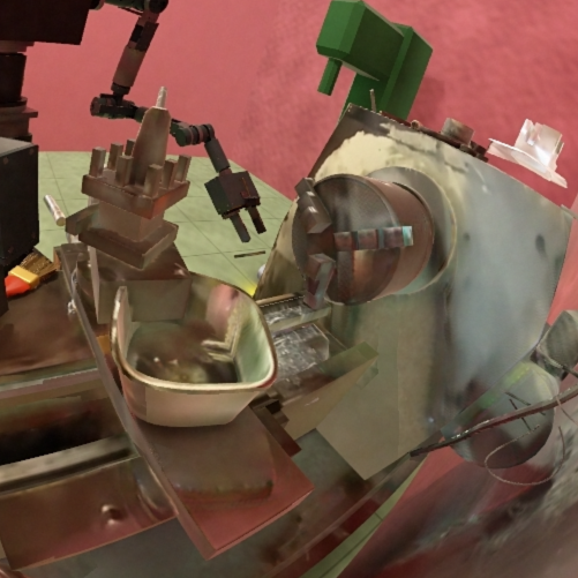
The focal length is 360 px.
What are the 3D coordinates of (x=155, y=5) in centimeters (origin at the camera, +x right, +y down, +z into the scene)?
(-34.5, -75.7, 69.4)

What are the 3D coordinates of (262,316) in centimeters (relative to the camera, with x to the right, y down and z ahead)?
(-2.1, 2.2, 27.8)

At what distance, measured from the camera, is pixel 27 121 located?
1.917 ft

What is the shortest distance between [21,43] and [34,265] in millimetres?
544

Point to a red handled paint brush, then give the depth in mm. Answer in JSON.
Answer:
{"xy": [32, 274], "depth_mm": 327}

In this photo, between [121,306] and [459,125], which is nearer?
[121,306]

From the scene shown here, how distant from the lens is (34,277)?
324mm

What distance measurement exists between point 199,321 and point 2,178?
20.0 cm

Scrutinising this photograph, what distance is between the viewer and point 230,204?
0.791 meters

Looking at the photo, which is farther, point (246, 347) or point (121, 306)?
point (246, 347)

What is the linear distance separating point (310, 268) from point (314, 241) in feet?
0.134

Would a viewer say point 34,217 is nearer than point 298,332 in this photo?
Yes

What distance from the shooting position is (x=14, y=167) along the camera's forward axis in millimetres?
180

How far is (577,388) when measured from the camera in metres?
0.243

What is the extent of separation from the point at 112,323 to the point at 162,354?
0.069m

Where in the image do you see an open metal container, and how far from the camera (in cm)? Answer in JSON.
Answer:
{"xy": [233, 355], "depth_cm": 30.0}

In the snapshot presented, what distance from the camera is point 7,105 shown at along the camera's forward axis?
511 mm

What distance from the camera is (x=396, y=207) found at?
32.9 cm

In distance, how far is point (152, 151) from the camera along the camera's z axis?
0.752 ft
